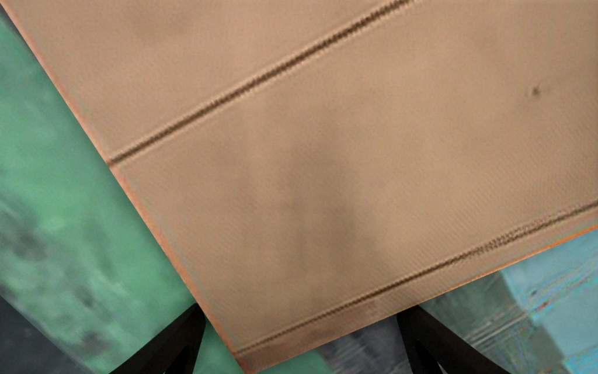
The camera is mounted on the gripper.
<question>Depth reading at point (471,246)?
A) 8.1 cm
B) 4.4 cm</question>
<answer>A</answer>
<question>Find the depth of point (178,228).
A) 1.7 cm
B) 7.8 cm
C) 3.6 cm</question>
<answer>B</answer>
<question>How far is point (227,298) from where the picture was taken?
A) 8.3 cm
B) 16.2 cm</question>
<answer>A</answer>
